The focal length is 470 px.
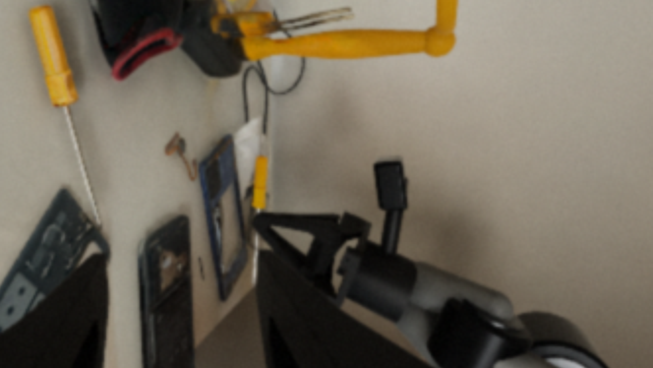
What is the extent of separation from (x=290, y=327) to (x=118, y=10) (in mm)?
223

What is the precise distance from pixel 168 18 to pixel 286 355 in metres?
0.235

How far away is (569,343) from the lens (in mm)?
436

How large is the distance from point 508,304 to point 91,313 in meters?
0.386

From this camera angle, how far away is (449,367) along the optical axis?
42.8cm

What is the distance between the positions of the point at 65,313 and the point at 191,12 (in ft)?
0.990

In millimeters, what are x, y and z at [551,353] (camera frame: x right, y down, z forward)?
(141, 115, 437)

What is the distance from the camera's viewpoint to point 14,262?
0.201m

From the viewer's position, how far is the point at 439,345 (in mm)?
435

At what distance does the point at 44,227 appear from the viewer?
22.2cm

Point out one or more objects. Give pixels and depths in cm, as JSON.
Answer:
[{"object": "black open phone", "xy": [160, 270], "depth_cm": 34.0}, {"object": "yellow handled screwdriver", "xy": [54, 58], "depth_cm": 20.1}]

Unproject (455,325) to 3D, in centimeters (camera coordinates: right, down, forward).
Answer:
(7.9, 10.1, 42.6)

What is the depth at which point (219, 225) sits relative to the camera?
1.522 feet

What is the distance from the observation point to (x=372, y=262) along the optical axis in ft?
1.492

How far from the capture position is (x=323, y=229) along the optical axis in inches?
17.84
